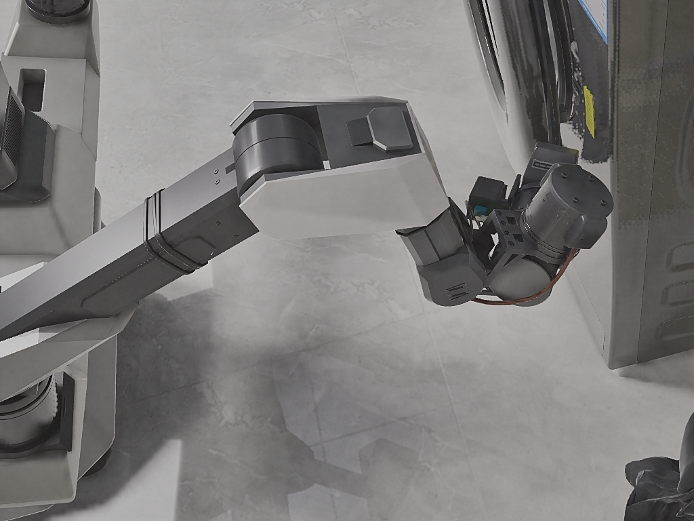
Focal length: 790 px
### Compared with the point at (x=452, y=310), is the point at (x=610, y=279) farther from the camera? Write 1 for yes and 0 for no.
0

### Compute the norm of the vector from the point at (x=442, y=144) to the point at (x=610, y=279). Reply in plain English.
My estimate is 1.9 ft.

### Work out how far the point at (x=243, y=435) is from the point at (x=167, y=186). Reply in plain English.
Approximately 1.9 ft.

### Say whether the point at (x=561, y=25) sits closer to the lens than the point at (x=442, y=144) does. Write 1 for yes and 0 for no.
1

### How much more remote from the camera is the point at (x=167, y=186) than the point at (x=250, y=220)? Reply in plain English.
Approximately 3.3 ft.

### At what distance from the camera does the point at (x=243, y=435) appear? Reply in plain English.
The depth is 4.0 ft.

